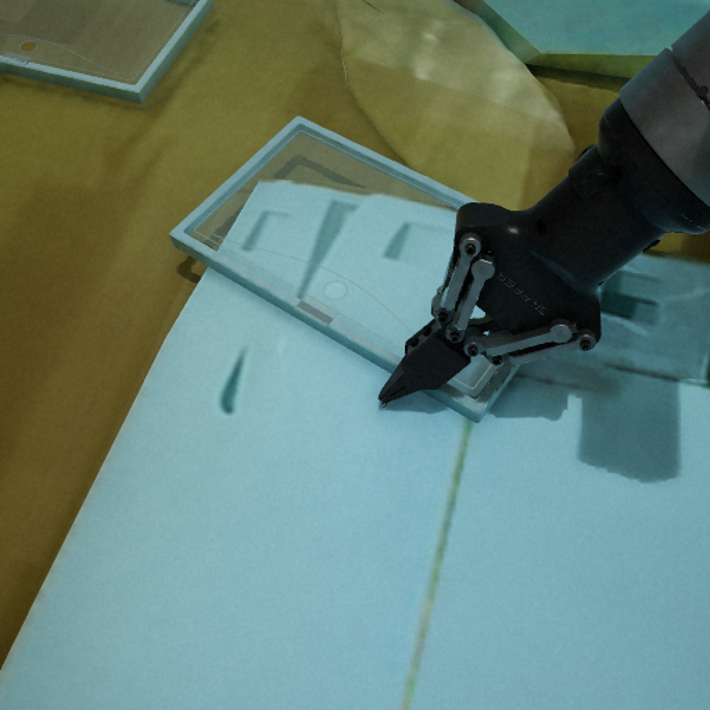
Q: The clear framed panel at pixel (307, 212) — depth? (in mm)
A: About 536 mm
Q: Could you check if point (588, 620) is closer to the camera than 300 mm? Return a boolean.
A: False
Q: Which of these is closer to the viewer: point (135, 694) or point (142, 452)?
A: Point (135, 694)
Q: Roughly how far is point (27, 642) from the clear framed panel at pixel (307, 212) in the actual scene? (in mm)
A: About 299 mm
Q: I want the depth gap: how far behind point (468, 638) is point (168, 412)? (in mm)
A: About 74 mm
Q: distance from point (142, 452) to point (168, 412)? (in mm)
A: About 28 mm
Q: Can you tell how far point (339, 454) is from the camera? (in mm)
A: About 452 mm
